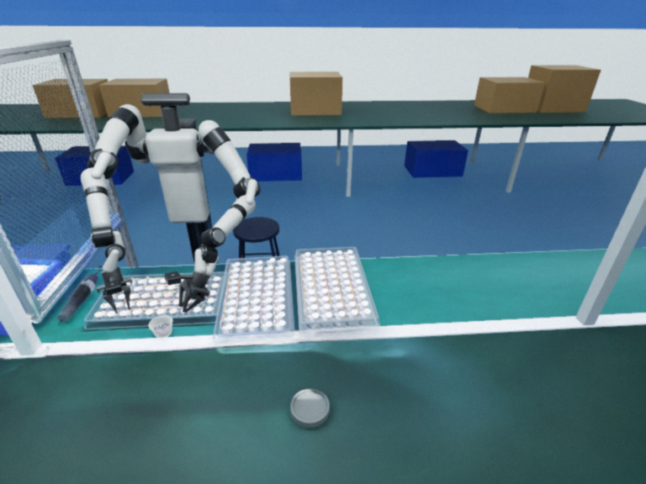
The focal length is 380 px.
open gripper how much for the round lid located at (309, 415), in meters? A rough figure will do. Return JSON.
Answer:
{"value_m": 0.1}
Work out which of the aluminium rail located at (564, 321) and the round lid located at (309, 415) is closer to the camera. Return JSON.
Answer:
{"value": "round lid"}
